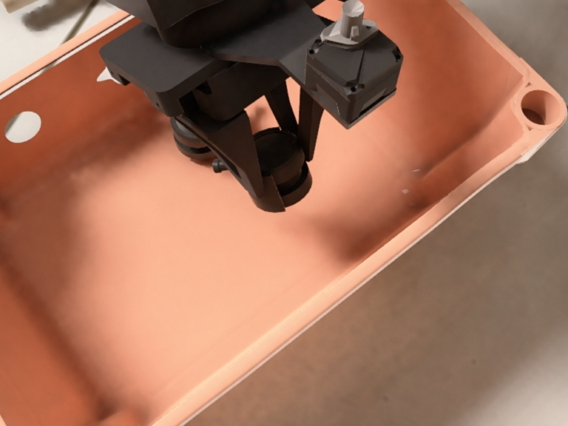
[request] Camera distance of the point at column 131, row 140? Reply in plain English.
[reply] The camera is 45.1 centimeters from the point at column 131, row 140.
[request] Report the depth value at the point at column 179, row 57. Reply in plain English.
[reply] Close to 28.7 centimeters.
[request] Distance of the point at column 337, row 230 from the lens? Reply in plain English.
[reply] Estimated at 43.6 centimeters.
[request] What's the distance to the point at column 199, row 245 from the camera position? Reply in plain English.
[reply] The point at column 199, row 245 sits about 42.8 centimeters away.
